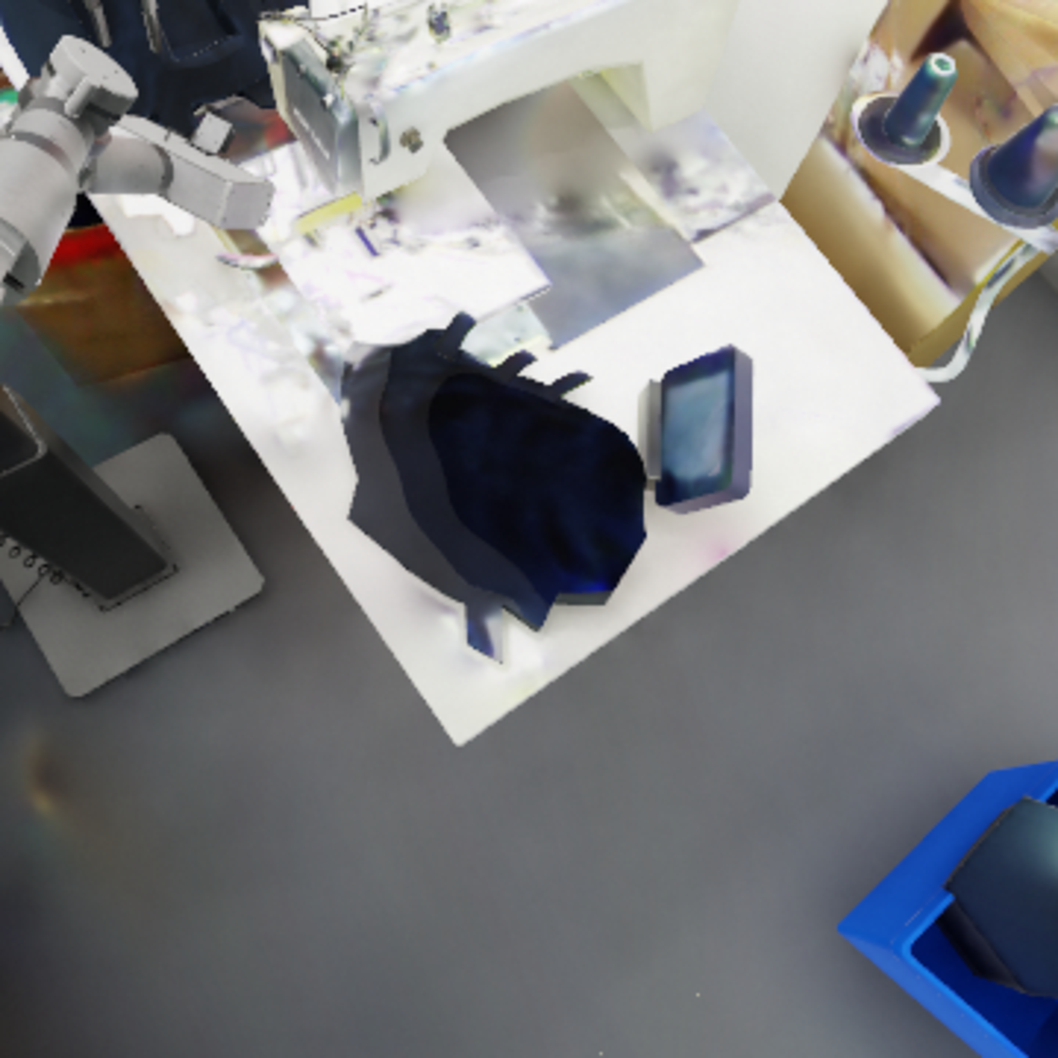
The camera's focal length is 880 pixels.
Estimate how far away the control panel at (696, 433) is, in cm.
127.9
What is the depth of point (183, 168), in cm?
80.0
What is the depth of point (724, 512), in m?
1.297
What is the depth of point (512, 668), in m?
1.178
